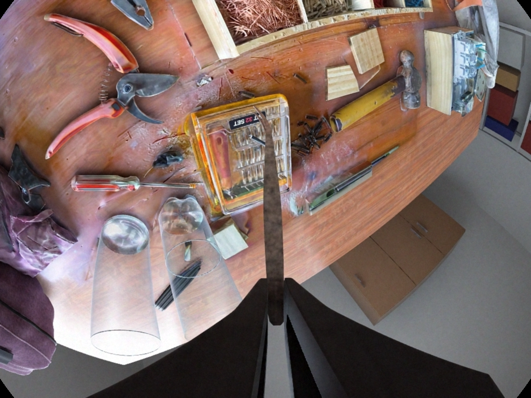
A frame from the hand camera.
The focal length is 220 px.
Q: How far forward is the pruning shears at pixel x=156, y=81, measured from the fingertips along where the gripper points?
A: About 114 mm
Q: How far forward is the long narrow block at pixel x=345, y=182, measured from the fingertips along where the gripper points?
A: About 265 mm
Q: How far forward is the wooden compartment box at pixel x=207, y=17, measured from the fingertips along where the gripper points?
A: About 99 mm
